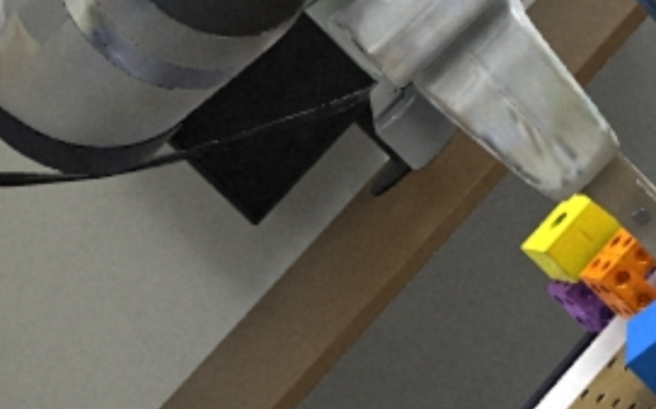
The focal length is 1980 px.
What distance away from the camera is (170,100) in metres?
0.804

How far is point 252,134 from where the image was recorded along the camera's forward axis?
1.010 metres

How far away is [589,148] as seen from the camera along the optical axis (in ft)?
2.556

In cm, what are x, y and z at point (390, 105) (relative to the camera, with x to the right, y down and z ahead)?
(2.7, -4.2, 84.7)

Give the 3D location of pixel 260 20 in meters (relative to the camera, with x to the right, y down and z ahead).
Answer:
(-0.026, -0.070, 0.761)

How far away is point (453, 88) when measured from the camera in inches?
30.84

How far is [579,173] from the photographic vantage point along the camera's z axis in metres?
0.781

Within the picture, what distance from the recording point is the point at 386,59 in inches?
30.91

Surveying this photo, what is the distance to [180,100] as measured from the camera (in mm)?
807

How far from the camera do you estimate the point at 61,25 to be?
786 millimetres

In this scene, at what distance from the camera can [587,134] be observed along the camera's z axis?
0.778m
